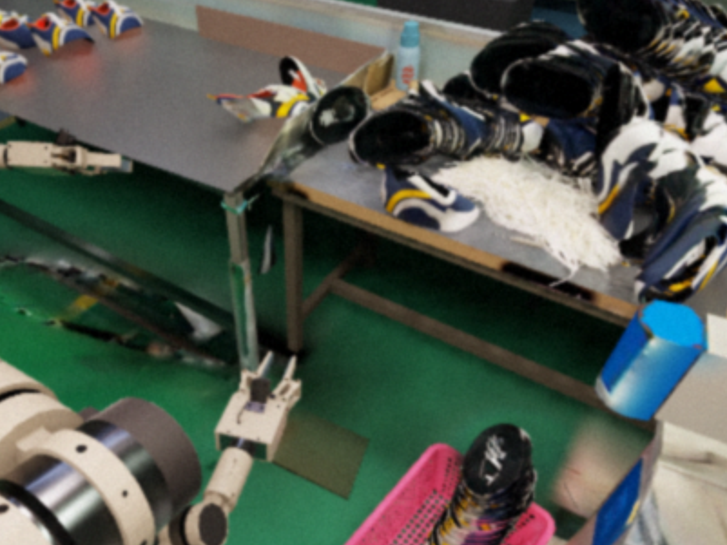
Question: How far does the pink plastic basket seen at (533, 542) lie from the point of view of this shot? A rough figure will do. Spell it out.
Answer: one hundred fifty centimetres

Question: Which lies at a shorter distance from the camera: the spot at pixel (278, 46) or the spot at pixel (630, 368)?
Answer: the spot at pixel (630, 368)

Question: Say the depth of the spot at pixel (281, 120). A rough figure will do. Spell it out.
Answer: one hundred seventy-eight centimetres

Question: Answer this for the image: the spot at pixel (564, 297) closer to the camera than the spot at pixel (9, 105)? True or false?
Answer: true

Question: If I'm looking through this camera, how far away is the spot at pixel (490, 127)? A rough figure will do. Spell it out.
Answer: one hundred fifty-six centimetres

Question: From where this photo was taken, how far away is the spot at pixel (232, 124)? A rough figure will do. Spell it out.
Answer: one hundred seventy-five centimetres

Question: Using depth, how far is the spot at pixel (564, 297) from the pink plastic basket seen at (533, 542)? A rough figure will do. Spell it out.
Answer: sixty-eight centimetres

